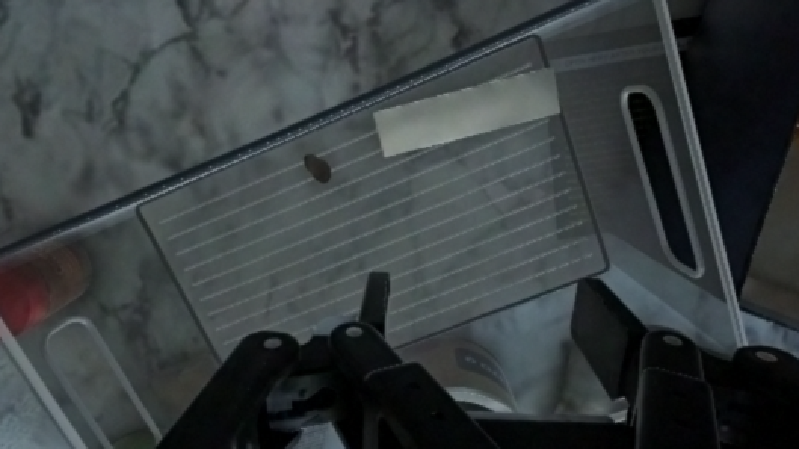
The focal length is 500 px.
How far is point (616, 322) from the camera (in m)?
0.134
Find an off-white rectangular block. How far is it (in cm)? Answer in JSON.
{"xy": [530, 102], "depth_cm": 25.7}
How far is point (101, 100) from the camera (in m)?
0.281
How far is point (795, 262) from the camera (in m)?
0.300
